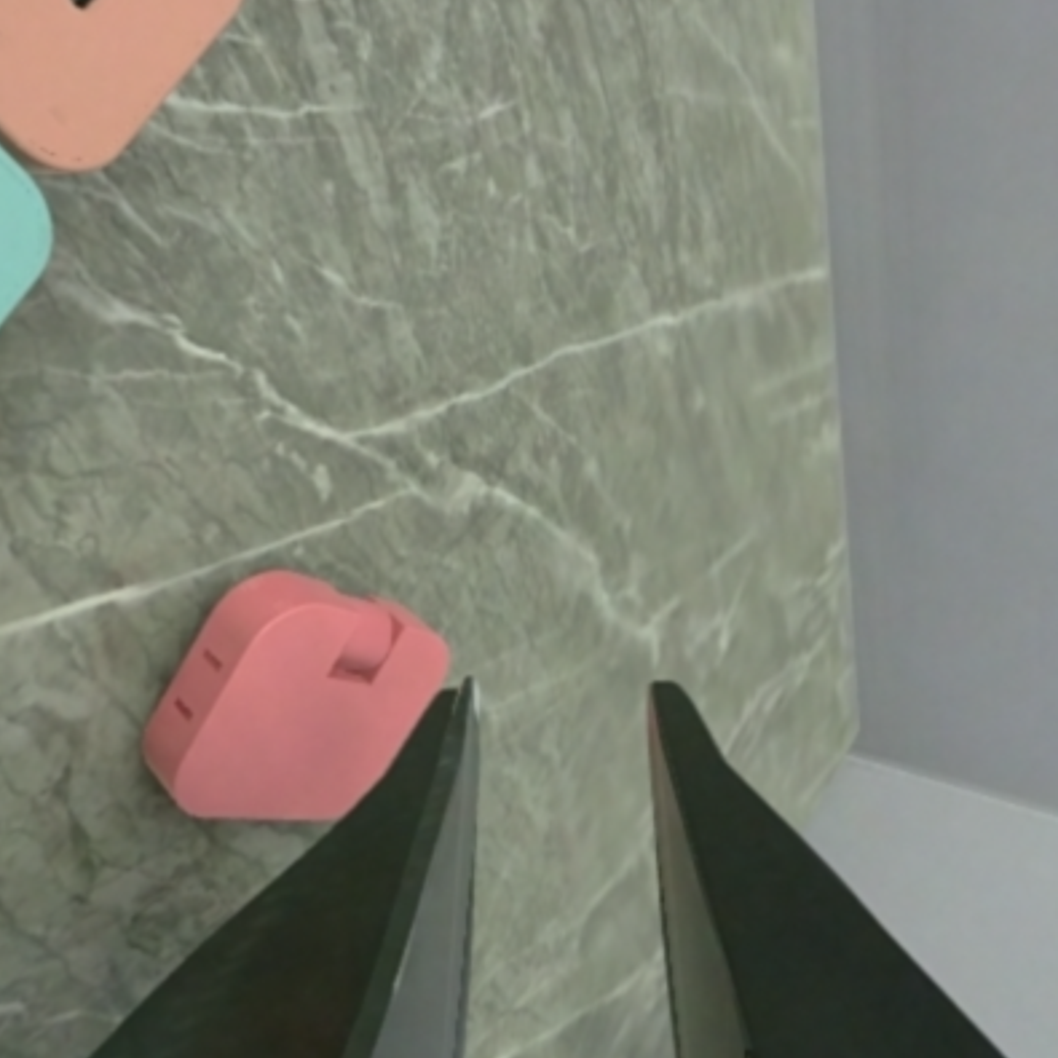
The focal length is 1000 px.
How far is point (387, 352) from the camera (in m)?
0.265
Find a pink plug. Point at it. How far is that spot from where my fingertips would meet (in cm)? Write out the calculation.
Where the fingertips would meet: at (573, 776), depth ≈ 15.3 cm
Pink plug: at (271, 729), depth ≈ 22.8 cm
Forward = object depth − fingertip depth = 22.8 − 15.3 = 7.5 cm
Right of the fingertips ≈ -6.8 cm
Down from the fingertips ≈ 0.5 cm
Straight-line distance = √(forward² + right² + down²) = √(7.5² + (-6.8)² + 0.5²) = 10.1 cm
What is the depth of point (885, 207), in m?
0.501
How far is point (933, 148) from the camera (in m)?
0.471
